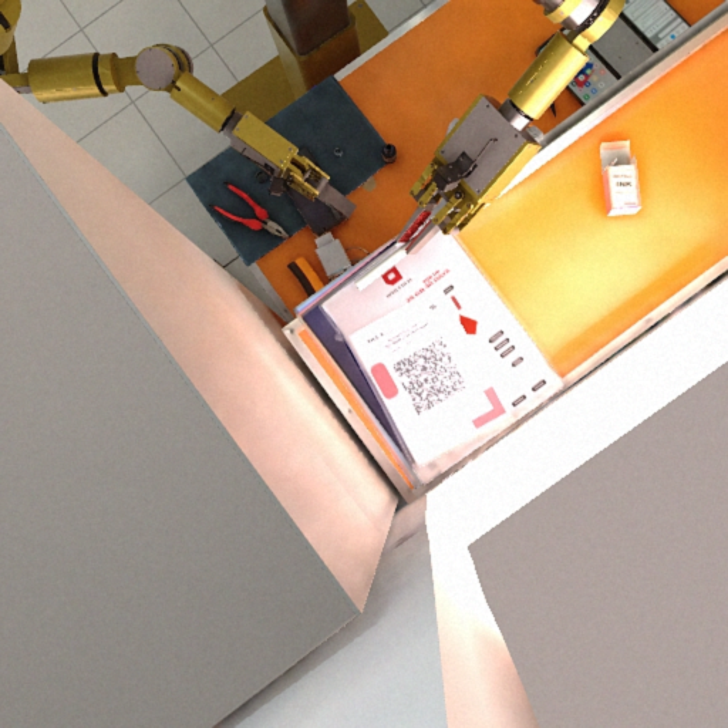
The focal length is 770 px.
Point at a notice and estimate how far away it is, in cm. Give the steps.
Position in the image: (437, 370)
Edges: (395, 311), (465, 441)
Size in pixels = sqrt((465 - 395)**2 + (441 - 311)**2) = 148 px
True size ~ 20.7 cm
Distance from the camera = focal length * true size / size in pixels = 770 * 20.7 / 148 = 107.7 cm
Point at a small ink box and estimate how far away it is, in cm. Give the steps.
Position in the image: (619, 159)
Edges: (603, 179), (638, 176)
Size in pixels = sqrt((638 - 603)**2 + (179 - 176)**2) = 35 px
True size ~ 4.6 cm
Distance from the camera = focal length * true size / size in pixels = 770 * 4.6 / 35 = 101.2 cm
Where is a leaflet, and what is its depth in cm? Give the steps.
Position in the image: (509, 366)
Edges: (372, 392), (503, 300)
Size in pixels = sqrt((503 - 372)**2 + (392 - 300)**2) = 160 px
True size ~ 22.4 cm
Distance from the camera = focal length * true size / size in pixels = 770 * 22.4 / 160 = 107.8 cm
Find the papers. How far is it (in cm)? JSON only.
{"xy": [400, 458], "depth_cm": 107.6}
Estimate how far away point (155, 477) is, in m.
0.415
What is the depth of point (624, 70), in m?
1.411
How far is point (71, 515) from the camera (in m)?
0.416
